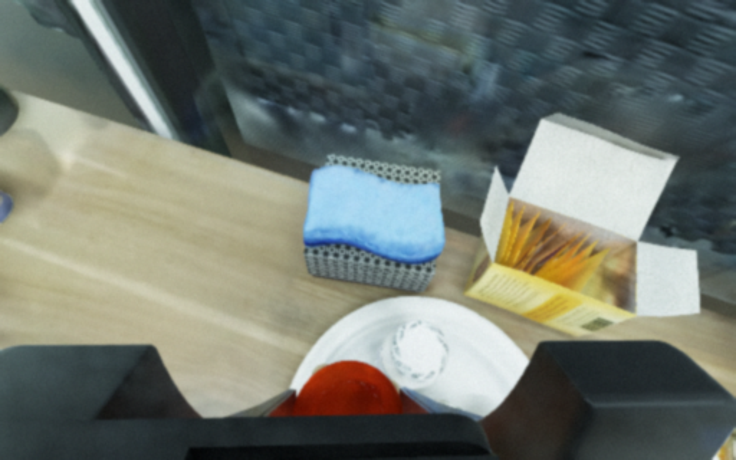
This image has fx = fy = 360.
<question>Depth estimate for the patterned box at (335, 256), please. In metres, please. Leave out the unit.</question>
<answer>0.294</answer>
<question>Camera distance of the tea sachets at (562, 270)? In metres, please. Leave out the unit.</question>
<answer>0.299</answer>
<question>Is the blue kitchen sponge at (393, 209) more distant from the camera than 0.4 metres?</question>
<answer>No.</answer>
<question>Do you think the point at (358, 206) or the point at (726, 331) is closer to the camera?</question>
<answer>point at (358, 206)</answer>
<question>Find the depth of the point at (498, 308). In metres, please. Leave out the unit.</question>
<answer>0.344</answer>
